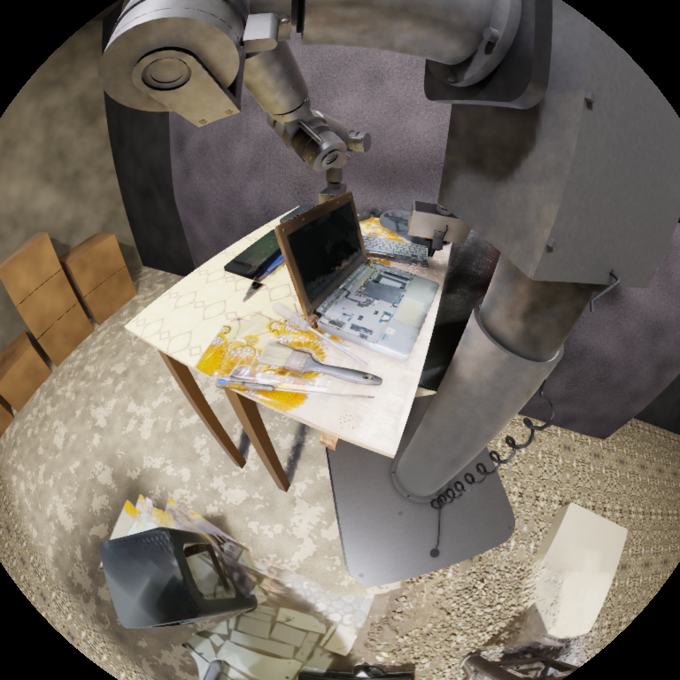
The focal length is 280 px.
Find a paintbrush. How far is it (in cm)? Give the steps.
Location: (289, 358)
Endpoints: (262, 351), (382, 379)
Size in pixels = sqrt((382 - 262)^2 + (379 - 351)^2) = 123 px
Physical size ≈ 20.3 cm
Distance = focal length * physical size / size in pixels = 280 * 20.3 / 123 = 46.2 cm
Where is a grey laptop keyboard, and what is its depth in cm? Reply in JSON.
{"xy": [390, 250], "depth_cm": 72.3}
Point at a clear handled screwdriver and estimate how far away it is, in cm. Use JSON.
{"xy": [280, 307], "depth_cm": 52.5}
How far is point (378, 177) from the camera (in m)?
0.978
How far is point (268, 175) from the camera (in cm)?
105.3
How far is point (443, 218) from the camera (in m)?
0.585
